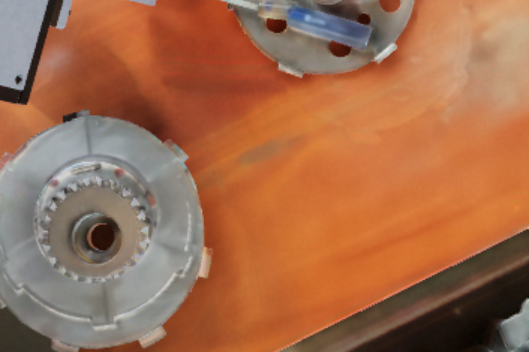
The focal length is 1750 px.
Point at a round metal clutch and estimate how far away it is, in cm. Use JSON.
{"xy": [26, 181], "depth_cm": 77.7}
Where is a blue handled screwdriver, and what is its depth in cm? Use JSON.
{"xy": [325, 26], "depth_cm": 80.2}
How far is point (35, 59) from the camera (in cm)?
71.7
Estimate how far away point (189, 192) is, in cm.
77.3
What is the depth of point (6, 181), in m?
0.78
